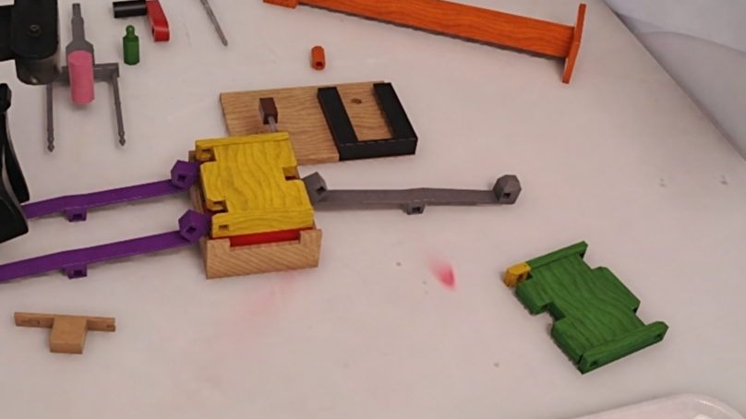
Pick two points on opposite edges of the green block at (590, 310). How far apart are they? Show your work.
Physical size ~ 8.6 cm
Endpoints: (543, 254), (629, 355)
Apparent size = sqrt((629 - 543)**2 + (355 - 254)**2) = 133 px
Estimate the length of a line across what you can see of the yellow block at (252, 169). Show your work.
Physical size ~ 6.9 cm
Endpoints: (201, 180), (295, 160)
Apparent size = sqrt((295 - 201)**2 + (180 - 160)**2) = 96 px
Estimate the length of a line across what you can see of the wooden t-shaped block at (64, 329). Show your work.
Physical size ~ 2.4 cm
Endpoints: (63, 353), (65, 314)
Apparent size = sqrt((65 - 63)**2 + (353 - 314)**2) = 39 px
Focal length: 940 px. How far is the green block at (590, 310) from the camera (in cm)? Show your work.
Distance from the camera = focal length * physical size / apparent size = 940 * 8.6 / 133 = 60.8 cm
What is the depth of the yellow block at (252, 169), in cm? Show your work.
Distance from the camera = focal length * physical size / apparent size = 940 * 6.9 / 96 = 67.6 cm
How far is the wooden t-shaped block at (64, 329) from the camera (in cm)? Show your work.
Distance from the camera = focal length * physical size / apparent size = 940 * 2.4 / 39 = 57.8 cm
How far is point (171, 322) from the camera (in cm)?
61.2
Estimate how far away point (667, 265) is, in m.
0.677
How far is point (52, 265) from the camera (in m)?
0.626
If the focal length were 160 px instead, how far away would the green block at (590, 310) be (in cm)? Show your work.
Distance from the camera = focal length * physical size / apparent size = 160 * 8.6 / 133 = 10.3 cm
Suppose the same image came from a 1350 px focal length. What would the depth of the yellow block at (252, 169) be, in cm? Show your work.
Distance from the camera = focal length * physical size / apparent size = 1350 * 6.9 / 96 = 97.0 cm
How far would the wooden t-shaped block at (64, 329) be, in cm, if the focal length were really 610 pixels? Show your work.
Distance from the camera = focal length * physical size / apparent size = 610 * 2.4 / 39 = 37.5 cm
